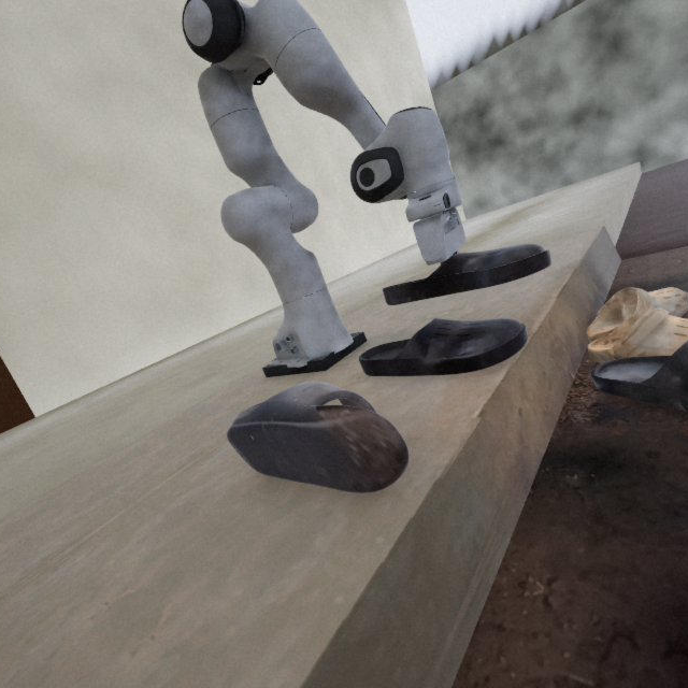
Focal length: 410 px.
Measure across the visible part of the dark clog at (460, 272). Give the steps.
True size ≈ 30.3 cm
Edge pixels: (385, 287), (550, 255)
Size in pixels = √((550 - 385)² + (287 - 255)²) = 168 px
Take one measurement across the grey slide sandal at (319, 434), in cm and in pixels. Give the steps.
True size ≈ 11.4 cm
Edge pixels: (310, 483), (330, 384)
Size in pixels = √((330 - 310)² + (483 - 384)²) = 101 px
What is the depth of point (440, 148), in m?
0.672
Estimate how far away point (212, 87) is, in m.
0.801
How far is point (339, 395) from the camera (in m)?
0.398
